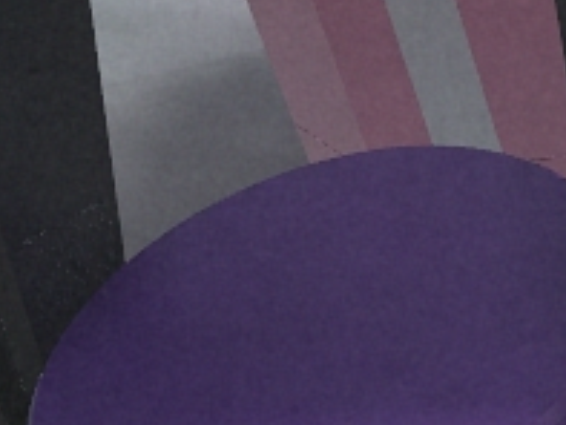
I want to know how far pixel (12, 383) is from the camera. Answer in a sentence.
=> The distance from the camera to pixel (12, 383) is 15.3 centimeters.
I want to know how far pixel (225, 61) is from the camera. Answer in a sentence.
=> The distance from the camera to pixel (225, 61) is 60.2 centimeters.
I want to know how far pixel (311, 170) is from the camera. Answer in a sentence.
=> The distance from the camera to pixel (311, 170) is 15.6 centimeters.
